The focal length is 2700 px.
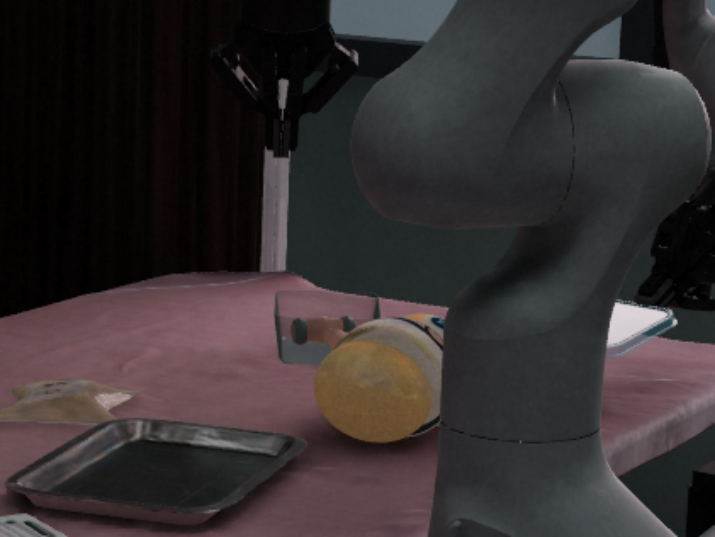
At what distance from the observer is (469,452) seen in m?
1.809

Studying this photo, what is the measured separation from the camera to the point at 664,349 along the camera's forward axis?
2776 millimetres

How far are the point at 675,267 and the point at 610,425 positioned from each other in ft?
0.619

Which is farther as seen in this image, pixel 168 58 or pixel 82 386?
pixel 168 58

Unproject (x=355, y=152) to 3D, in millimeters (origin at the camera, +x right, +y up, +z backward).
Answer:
(-1, 76, -1761)

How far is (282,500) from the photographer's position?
2176mm

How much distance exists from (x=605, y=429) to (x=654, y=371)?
255 mm

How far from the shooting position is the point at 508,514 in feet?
5.892

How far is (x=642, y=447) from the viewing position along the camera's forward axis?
244.8 centimetres

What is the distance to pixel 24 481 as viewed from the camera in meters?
2.148

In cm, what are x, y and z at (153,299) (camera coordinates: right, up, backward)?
(-21.9, -3.4, -290.0)

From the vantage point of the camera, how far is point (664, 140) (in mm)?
1791

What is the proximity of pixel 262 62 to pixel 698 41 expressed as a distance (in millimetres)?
590

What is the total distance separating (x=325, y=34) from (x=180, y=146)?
0.922 m

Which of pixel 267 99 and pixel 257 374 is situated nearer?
pixel 267 99

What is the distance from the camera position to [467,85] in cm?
172.7

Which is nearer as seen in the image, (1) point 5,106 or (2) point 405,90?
(2) point 405,90
